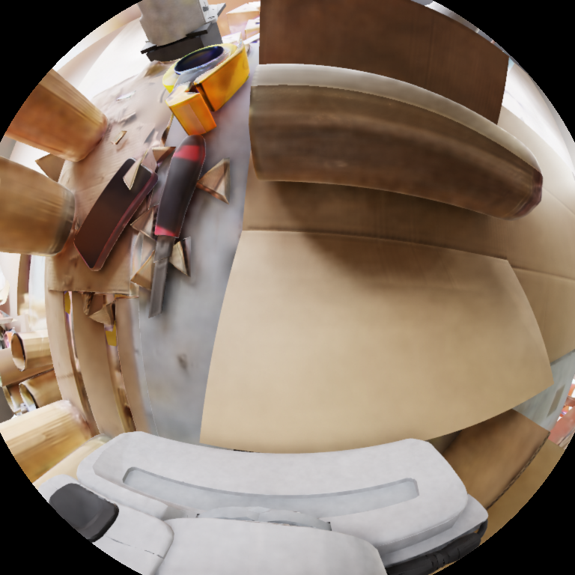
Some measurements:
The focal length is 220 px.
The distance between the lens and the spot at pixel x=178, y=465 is 0.081 meters.
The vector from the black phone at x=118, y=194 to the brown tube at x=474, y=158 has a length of 0.393 meters.
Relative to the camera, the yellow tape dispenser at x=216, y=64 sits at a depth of 0.173 meters.
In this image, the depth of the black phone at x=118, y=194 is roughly 0.216 meters.
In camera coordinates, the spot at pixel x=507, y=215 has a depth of 0.162 meters.
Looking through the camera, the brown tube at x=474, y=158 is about 0.117 meters away.
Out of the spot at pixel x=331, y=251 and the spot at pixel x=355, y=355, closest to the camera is the spot at pixel x=355, y=355.
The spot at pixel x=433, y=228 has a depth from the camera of 0.223 meters.
